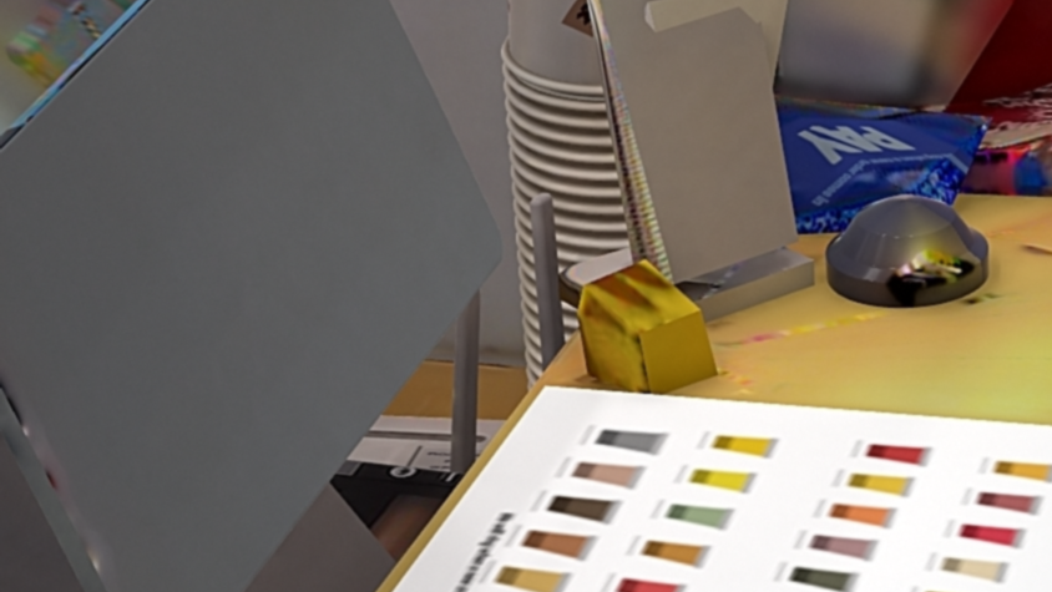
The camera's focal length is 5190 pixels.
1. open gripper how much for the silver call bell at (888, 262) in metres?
0.07
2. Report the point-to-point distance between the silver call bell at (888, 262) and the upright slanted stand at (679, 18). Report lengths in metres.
0.14
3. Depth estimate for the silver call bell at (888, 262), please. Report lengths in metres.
2.26
